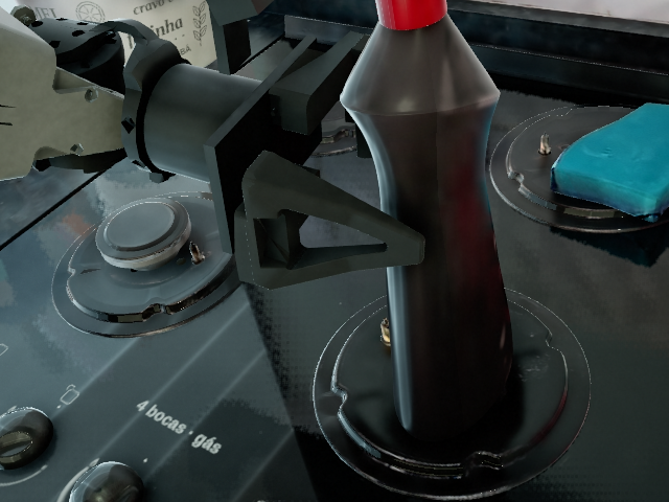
The surface at [436, 75] and the blue sponge at [603, 163] differ in depth, and the closer of them is the surface at [436, 75].
Seen from the camera, of the grey burner cap at [143, 232] and the black bottle at [414, 56] the further one is the grey burner cap.
The range from the camera to the surface at [355, 268] is 353mm.
The real-world distance between the blue sponge at [603, 163] and the grey burner cap at [143, 232] is approximately 324mm.
The surface at [332, 61] and the surface at [317, 388] are 193mm apart.
The surface at [180, 33] has a depth from the camera of 782mm.
Subtracting the depth of the surface at [332, 61] from that of the surface at [317, 388] gives 78mm.
The depth of the surface at [194, 234] is 601mm.
